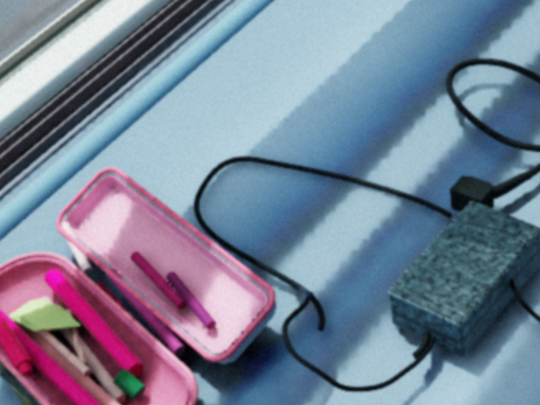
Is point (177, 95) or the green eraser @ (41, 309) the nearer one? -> the green eraser @ (41, 309)
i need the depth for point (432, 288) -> about 100.6 cm
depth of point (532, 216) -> about 110.0 cm
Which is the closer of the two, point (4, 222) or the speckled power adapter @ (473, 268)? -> the speckled power adapter @ (473, 268)
